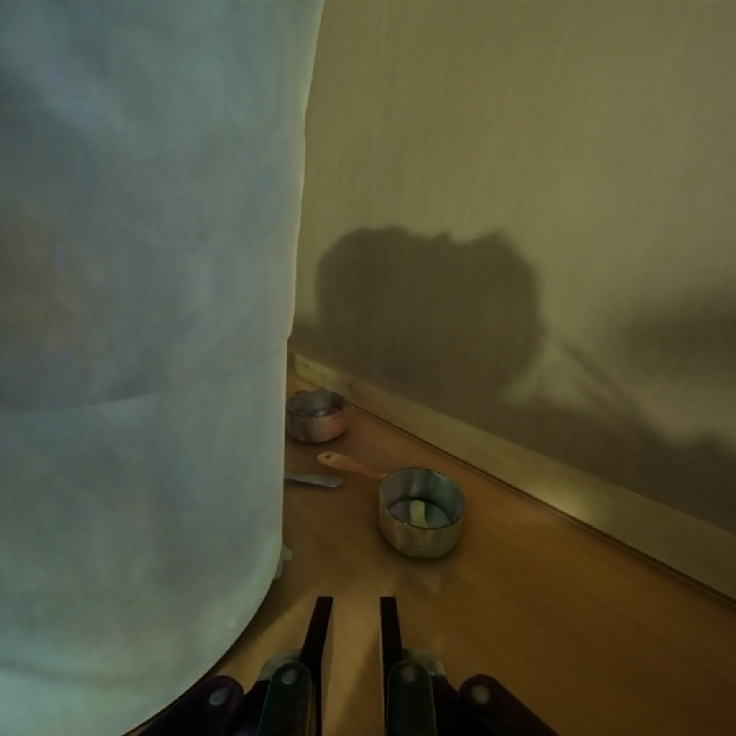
Operator: Which one is less deep in the scene, the measuring cup at (305, 403) or pixel (466, 7)?
Robot: Pixel (466, 7) is in front.
Operator: Give the 3D distance separating pixel (627, 273) and the measuring cup at (305, 403).
Robot: Straight line: 0.329 meters.
Operator: Please report the distance between the lens and pixel (285, 136).
Robot: Looks like 0.083 meters.
Operator: What is the depth value of pixel (429, 183)?
Robot: 0.286 meters, roughly.
Operator: depth check: pixel (522, 167) vs pixel (709, 504), which is farther
Robot: Pixel (522, 167) is deeper.
Operator: How far is pixel (466, 7) away from pixel (169, 328)?
Robot: Roughly 0.346 meters in a straight line.
Operator: Tell me which of pixel (627, 273) and pixel (169, 328) is more distant from the lens.
Robot: It's pixel (627, 273).
Operator: Calculate the distance from pixel (285, 136) to pixel (429, 183).
Robot: It's about 0.246 meters.
